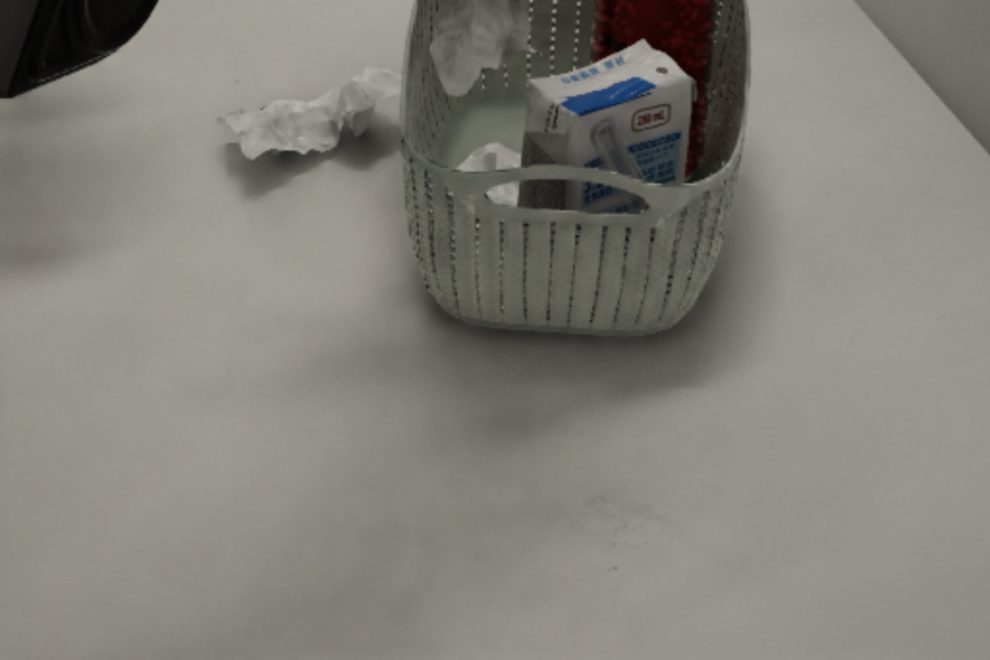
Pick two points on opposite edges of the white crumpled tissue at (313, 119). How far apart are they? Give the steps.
Actual span ≈ 2.6 cm
Opposite edges: (308, 102), (323, 152)
Apparent span = sqrt((323 - 308)^2 + (152 - 102)^2) = 52 px
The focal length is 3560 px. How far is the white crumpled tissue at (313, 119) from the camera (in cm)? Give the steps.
Depth = focal length * actual span / apparent span = 3560 * 2.6 / 52 = 178.0 cm
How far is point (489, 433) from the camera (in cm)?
152.4
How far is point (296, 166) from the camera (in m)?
1.677
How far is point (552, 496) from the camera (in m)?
1.493
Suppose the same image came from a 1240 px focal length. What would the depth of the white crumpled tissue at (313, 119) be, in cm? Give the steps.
Depth = focal length * actual span / apparent span = 1240 * 2.6 / 52 = 62.0 cm
